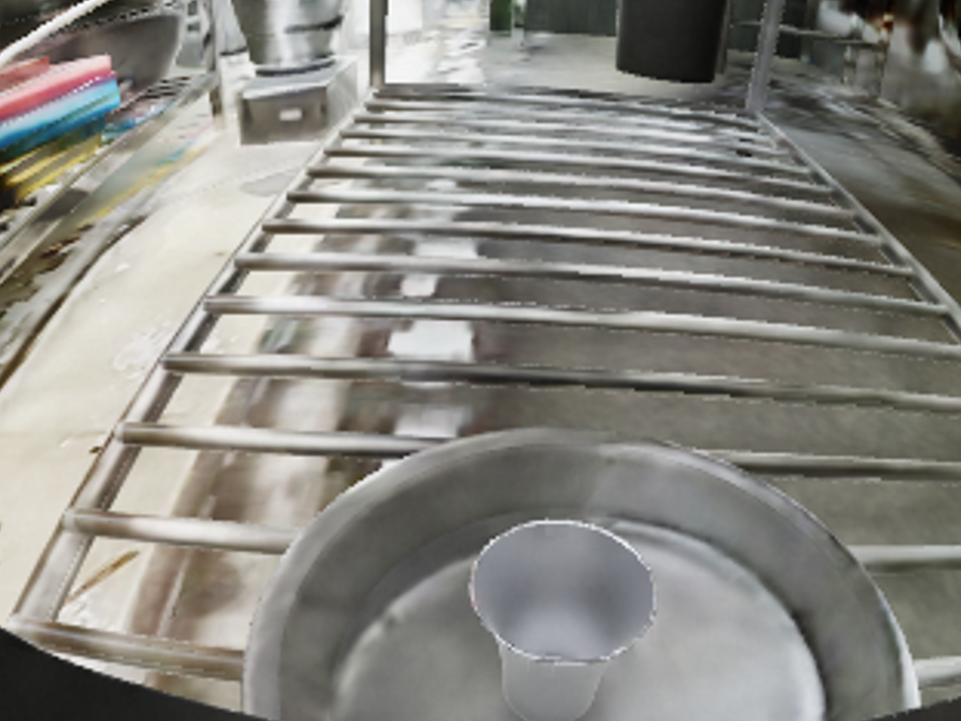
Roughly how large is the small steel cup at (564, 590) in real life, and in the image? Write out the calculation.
Actual size ≈ 6.4 cm
Endpoints: (502, 672), (609, 533)
Apparent size = √((609 − 502)² + (672 − 533)²) = 175 px
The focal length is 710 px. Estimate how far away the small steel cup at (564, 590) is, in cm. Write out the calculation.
Depth = focal length × actual size ÷ apparent size = 710 × 6.4 ÷ 175 = 26.0 cm
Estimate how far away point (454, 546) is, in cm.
34.0
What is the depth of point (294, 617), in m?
0.26
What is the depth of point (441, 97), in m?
1.06
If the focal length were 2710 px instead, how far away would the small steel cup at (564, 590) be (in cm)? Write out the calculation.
Depth = focal length × actual size ÷ apparent size = 2710 × 6.4 ÷ 175 = 99.1 cm
